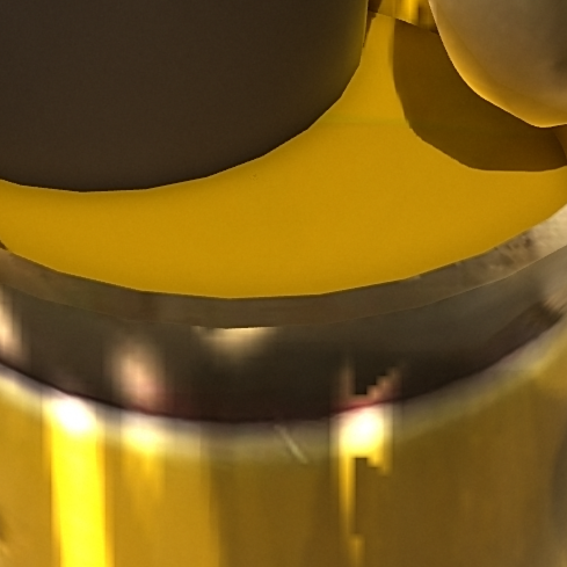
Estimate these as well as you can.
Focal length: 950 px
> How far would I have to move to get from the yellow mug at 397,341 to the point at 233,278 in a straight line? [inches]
About 1 inch
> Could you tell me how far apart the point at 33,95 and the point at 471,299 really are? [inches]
About 2 inches
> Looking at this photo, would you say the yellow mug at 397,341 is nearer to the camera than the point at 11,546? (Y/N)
Y
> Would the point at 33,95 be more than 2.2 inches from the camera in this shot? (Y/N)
Y
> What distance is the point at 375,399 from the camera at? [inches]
About 3 inches
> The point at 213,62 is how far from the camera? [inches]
About 4 inches
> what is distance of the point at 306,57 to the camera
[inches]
About 4 inches
